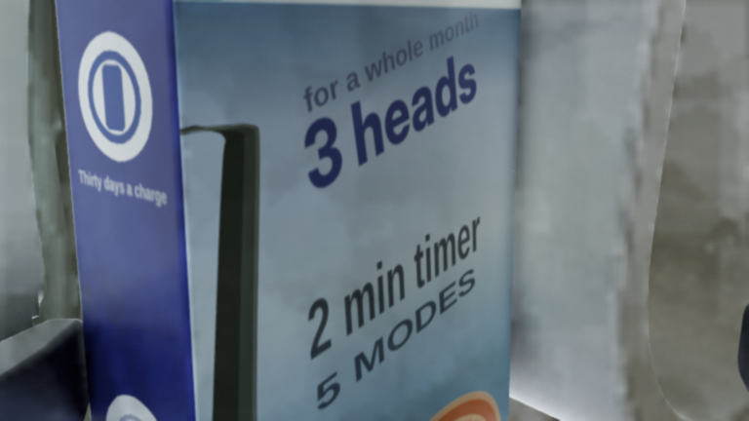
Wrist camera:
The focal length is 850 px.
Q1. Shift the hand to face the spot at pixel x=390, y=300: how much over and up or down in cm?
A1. left by 0.3, up by 0.0

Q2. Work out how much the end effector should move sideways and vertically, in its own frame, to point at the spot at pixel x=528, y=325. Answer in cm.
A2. right by 2.6, down by 2.2

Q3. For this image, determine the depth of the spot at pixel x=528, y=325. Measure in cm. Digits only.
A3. 16.7

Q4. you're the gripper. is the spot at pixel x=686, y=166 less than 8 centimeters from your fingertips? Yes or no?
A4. No

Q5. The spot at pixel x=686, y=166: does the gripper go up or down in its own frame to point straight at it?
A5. down

